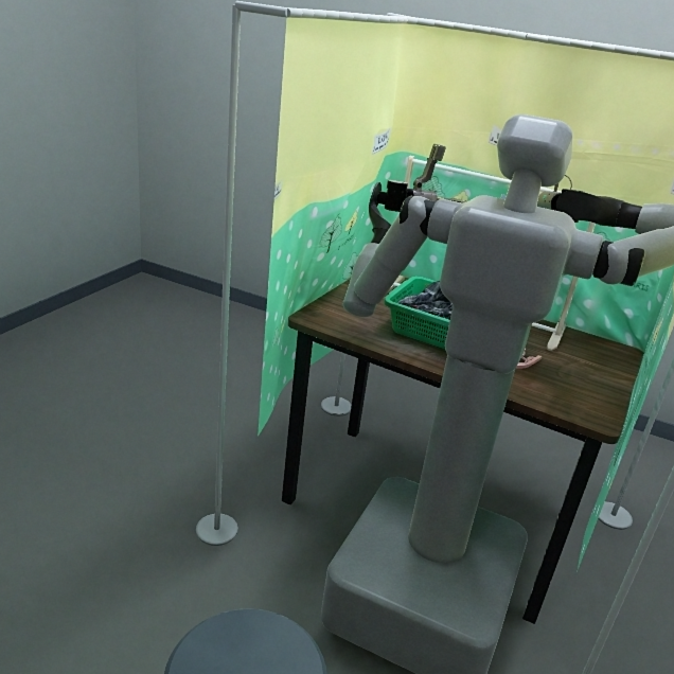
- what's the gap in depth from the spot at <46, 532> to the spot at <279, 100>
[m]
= 1.10
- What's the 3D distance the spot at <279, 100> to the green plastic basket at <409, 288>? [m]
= 1.58
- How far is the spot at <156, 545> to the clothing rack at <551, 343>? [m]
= 1.43
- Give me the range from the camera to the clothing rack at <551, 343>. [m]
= 2.07
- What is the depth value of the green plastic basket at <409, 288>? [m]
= 2.14
